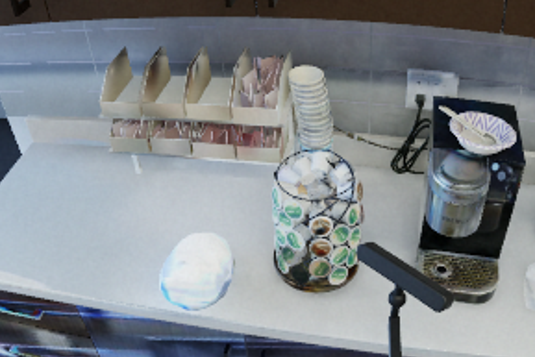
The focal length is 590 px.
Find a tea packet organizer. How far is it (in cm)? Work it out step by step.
Location: (215, 102)
Edges: (196, 53), (200, 158)
Span in pixels = sqrt((200 - 196)^2 + (158 - 53)^2) = 105 px
Physical span ≈ 27.2 cm
Distance from the camera = focal length * physical span / span in pixels = 590 * 27.2 / 105 = 152.8 cm
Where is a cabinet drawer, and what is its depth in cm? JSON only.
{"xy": [74, 320], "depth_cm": 154.9}
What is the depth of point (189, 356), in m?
1.50
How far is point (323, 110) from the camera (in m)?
1.40
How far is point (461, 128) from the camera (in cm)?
117.4
